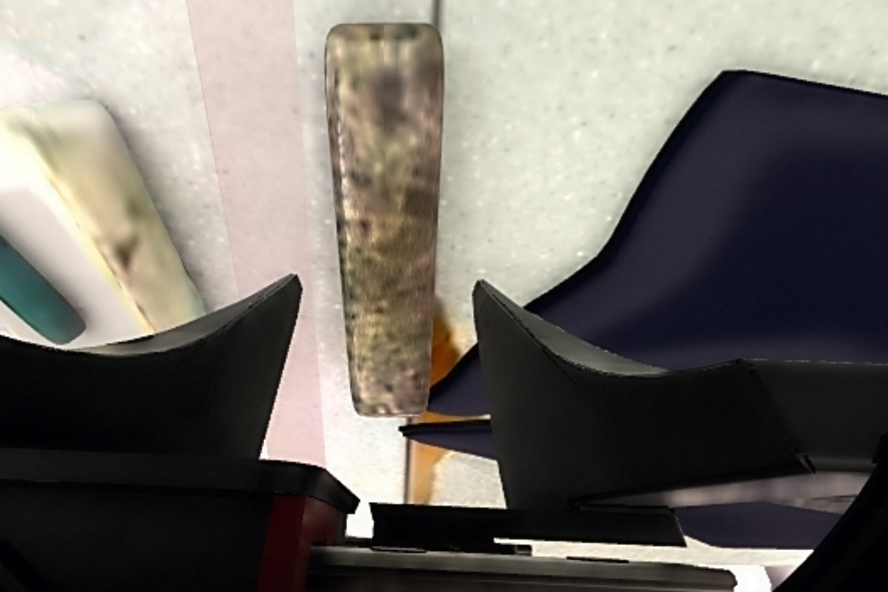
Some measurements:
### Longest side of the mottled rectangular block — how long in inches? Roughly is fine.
8 inches.

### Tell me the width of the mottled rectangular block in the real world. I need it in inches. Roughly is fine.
2 inches.

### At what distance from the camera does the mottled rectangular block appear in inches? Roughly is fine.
6 inches.

